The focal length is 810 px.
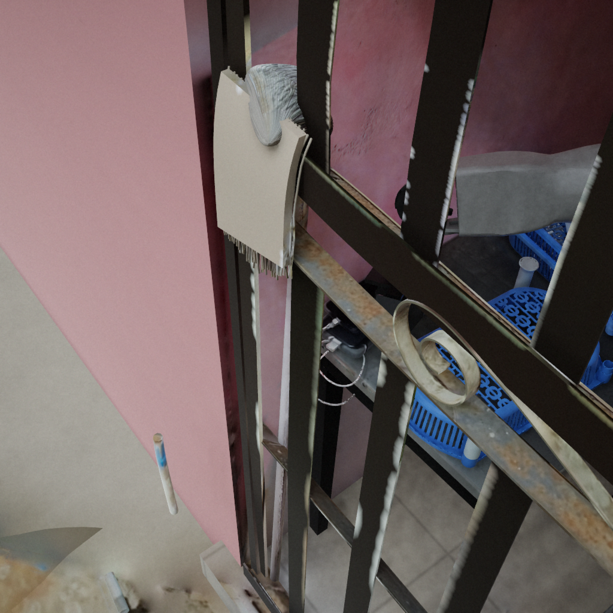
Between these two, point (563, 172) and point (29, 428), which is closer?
point (563, 172)

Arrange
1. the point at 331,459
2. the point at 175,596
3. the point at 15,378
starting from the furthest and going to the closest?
the point at 15,378 → the point at 175,596 → the point at 331,459

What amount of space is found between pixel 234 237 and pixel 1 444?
137.1cm

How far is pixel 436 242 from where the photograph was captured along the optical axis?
2.172 ft

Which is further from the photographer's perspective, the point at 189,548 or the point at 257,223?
the point at 189,548

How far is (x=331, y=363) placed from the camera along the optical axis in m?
1.288

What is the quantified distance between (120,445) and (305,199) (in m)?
1.424

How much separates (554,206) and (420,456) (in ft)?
1.386

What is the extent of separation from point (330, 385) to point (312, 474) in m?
0.327

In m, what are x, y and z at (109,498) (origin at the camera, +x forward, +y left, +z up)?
(1.933, 0.470, -0.460)

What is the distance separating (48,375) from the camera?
7.143 feet

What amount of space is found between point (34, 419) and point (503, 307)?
1308mm

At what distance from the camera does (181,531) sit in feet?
6.170

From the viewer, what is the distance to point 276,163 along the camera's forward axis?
75.1 cm

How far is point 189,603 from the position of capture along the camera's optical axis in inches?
69.68

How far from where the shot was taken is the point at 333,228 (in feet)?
2.436

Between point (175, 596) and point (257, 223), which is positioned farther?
point (175, 596)

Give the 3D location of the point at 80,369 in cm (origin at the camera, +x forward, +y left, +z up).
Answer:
(219.3, 61.3, -17.0)

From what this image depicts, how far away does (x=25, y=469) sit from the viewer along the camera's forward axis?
1980 mm

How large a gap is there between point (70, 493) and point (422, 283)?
151.3 cm

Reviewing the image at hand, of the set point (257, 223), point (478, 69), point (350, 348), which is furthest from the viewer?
point (350, 348)

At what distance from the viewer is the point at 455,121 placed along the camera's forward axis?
1.889 feet

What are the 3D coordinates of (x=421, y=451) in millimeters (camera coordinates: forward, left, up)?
(1193, -170, -214)
